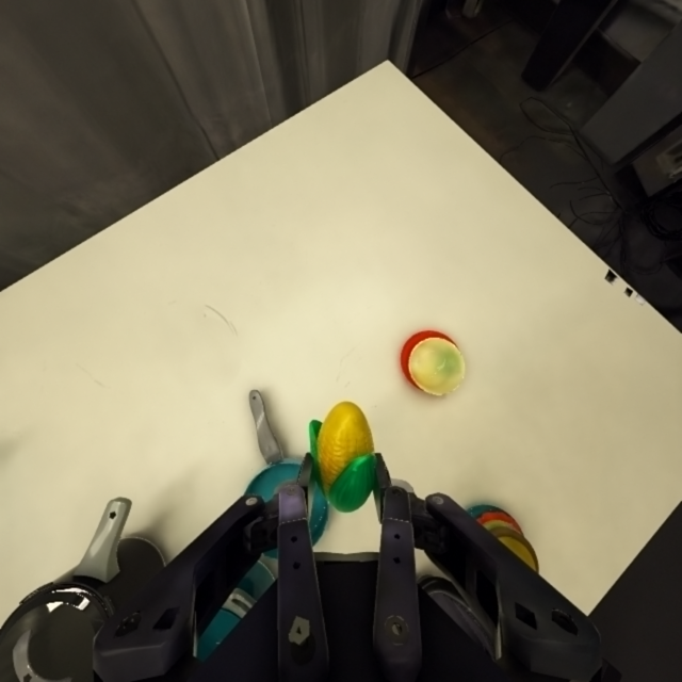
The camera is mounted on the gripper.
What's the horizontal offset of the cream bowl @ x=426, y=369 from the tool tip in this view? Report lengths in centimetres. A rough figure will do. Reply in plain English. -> The left/right gap between the gripper fingers and the cream bowl @ x=426, y=369 measures 13 cm to the right.
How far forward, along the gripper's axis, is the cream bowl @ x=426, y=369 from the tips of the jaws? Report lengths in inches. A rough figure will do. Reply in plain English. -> The axial distance from the jaws to the cream bowl @ x=426, y=369 is 8 in.
